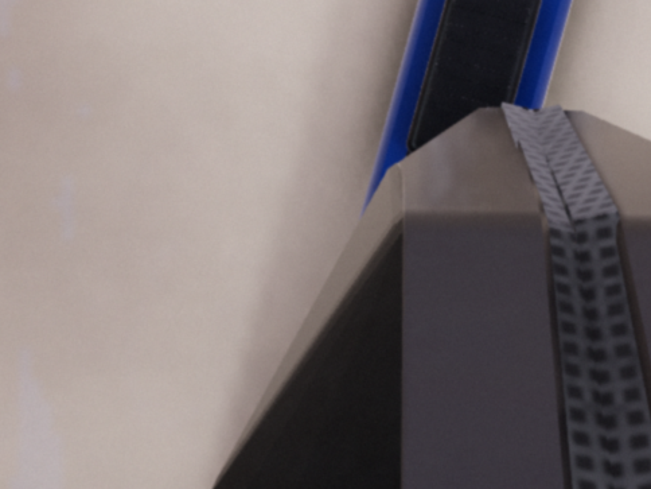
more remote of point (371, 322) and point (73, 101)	point (73, 101)
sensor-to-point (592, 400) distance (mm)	66
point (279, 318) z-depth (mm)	150
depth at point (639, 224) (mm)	75
